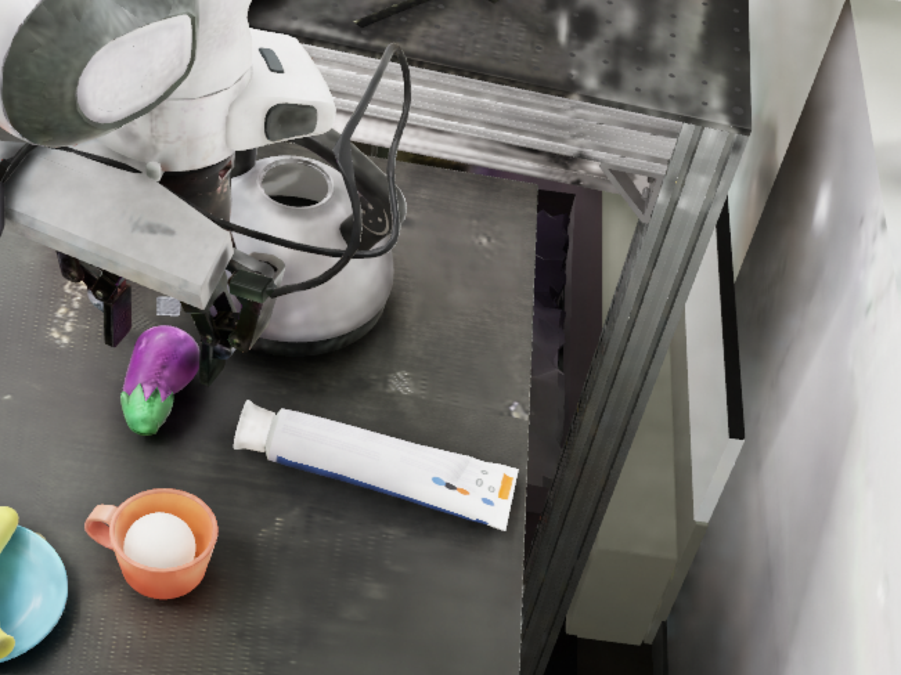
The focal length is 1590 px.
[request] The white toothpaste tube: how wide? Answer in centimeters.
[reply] 3.5 centimetres.
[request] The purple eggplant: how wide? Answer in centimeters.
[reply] 3.3 centimetres.
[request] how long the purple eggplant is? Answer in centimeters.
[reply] 6.8 centimetres.
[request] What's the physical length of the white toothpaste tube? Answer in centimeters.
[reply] 15.5 centimetres.
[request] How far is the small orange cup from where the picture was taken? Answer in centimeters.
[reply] 91.2 centimetres.
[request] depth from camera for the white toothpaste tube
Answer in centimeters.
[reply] 96.5 centimetres.
